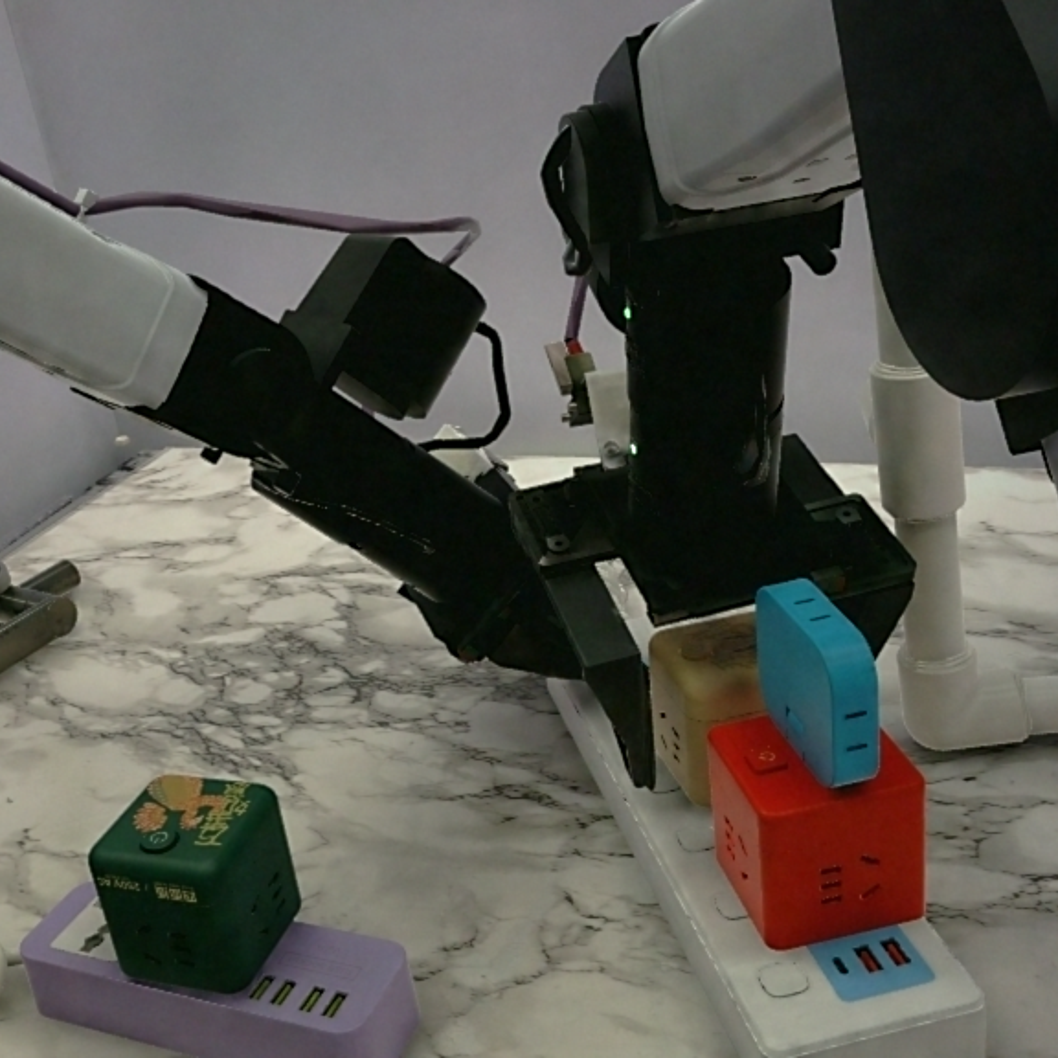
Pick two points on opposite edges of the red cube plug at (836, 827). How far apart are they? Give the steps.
True size ~ 8.1 cm
Edges: (714, 837), (925, 821)
Size in the image = sqrt((925 - 714)**2 + (837 - 821)**2) = 212 px
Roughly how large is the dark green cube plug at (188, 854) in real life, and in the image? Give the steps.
True size ~ 8.5 cm
Edges: (170, 775), (221, 993)
Size in the image = sqrt((221 - 170)**2 + (993 - 775)**2) = 224 px
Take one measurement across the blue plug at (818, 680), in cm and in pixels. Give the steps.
True size ~ 7.2 cm
Edges: (797, 580), (841, 784)
Size in the image = sqrt((841 - 797)**2 + (784 - 580)**2) = 209 px
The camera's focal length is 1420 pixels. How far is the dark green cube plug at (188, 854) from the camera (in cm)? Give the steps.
Distance from the camera = focal length * true size / size in the image = 1420 * 8.5 / 224 = 53.9 cm
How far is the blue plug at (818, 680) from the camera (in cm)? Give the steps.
Distance from the camera = focal length * true size / size in the image = 1420 * 7.2 / 209 = 48.9 cm
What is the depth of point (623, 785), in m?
0.607
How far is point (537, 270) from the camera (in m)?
1.002
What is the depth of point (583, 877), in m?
0.603
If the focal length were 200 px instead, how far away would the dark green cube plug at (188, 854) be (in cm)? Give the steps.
Distance from the camera = focal length * true size / size in the image = 200 * 8.5 / 224 = 7.6 cm
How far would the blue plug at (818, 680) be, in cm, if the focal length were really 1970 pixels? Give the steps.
Distance from the camera = focal length * true size / size in the image = 1970 * 7.2 / 209 = 67.9 cm
